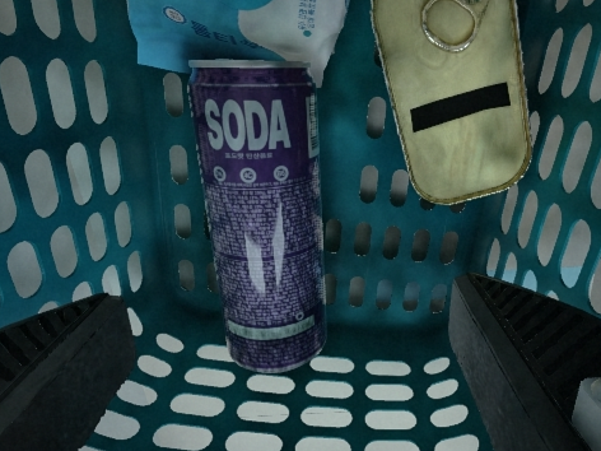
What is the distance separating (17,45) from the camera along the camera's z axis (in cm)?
16.4

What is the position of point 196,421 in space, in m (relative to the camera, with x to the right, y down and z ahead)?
(-0.049, 0.097, 0.213)

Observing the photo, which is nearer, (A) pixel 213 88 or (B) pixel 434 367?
(A) pixel 213 88

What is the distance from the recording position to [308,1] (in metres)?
0.177

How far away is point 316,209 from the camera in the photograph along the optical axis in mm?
201

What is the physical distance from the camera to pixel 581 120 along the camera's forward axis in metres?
0.137

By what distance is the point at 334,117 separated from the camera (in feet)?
0.719

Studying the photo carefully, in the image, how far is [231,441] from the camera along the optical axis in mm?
333

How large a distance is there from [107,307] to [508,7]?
0.173m

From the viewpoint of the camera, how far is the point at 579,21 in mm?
141

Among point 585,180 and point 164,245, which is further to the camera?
point 164,245

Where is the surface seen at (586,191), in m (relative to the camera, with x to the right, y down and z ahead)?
(0.104, -0.012, 0.132)

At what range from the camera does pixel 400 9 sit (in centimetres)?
15.5

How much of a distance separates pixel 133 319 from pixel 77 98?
16.2 cm

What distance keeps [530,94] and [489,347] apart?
139 mm

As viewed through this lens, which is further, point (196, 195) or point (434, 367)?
point (434, 367)

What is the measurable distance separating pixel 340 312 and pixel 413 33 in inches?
6.78
